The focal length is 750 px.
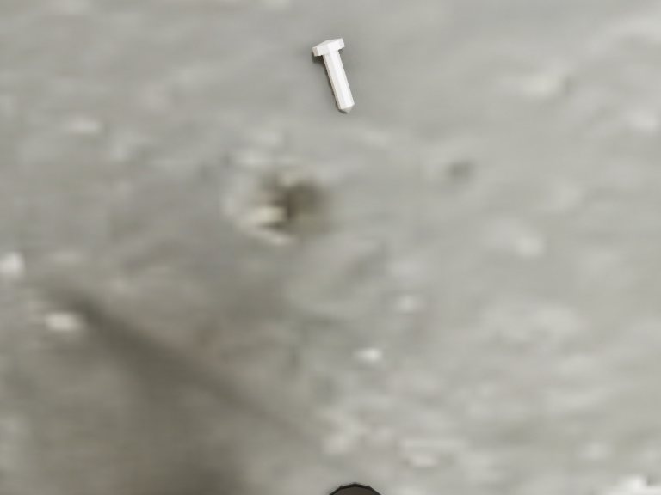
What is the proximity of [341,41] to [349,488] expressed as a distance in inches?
2.84

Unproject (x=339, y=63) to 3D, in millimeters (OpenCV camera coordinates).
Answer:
(1, -27, 109)

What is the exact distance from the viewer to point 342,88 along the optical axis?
110 mm

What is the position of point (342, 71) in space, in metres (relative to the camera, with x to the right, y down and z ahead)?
(0.002, -0.026, 0.109)

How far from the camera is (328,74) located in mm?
110

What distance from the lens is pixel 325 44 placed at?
0.107 metres

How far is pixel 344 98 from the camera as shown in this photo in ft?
0.361

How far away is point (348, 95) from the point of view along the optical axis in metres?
0.110

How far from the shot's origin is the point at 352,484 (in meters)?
0.126

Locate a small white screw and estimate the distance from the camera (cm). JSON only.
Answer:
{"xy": [333, 73], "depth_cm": 10.9}

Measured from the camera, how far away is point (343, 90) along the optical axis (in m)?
0.110

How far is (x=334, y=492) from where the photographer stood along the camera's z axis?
12.5 cm
